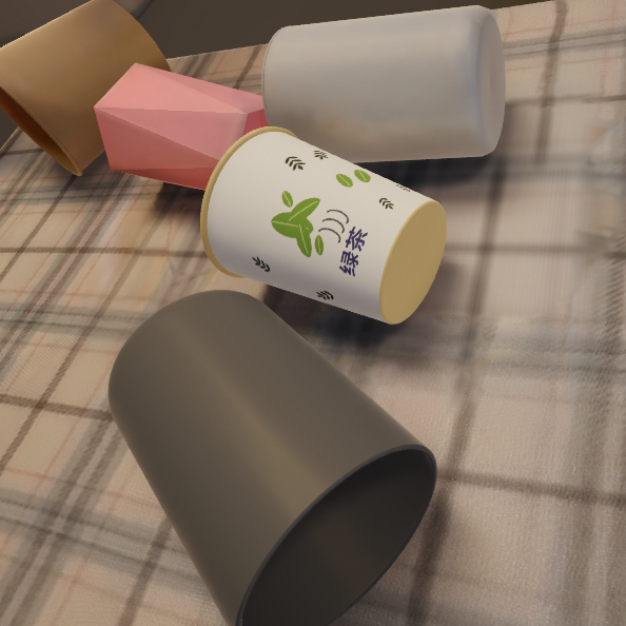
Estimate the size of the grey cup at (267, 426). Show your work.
Actual span ~ 11.8 cm
Edges: (193, 293), (362, 597)
Span in the image = sqrt((362 - 193)**2 + (597 - 293)**2) = 348 px
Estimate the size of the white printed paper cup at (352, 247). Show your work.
Actual span ~ 10.2 cm
Edges: (209, 179), (430, 285)
Span in the image = sqrt((430 - 209)**2 + (285 - 179)**2) = 245 px
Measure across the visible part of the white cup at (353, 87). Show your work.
Actual span ~ 11.8 cm
Edges: (261, 92), (505, 79)
Span in the image = sqrt((505 - 261)**2 + (92 - 79)**2) = 244 px
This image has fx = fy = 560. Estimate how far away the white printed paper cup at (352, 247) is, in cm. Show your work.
Distance from the camera = focal length * actual span / span in the image = 560 * 10.2 / 245 = 23.3 cm
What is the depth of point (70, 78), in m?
0.344
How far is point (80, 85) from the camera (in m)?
0.348
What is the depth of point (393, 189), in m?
0.219
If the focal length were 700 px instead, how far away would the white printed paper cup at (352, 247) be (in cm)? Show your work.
Distance from the camera = focal length * actual span / span in the image = 700 * 10.2 / 245 = 29.1 cm
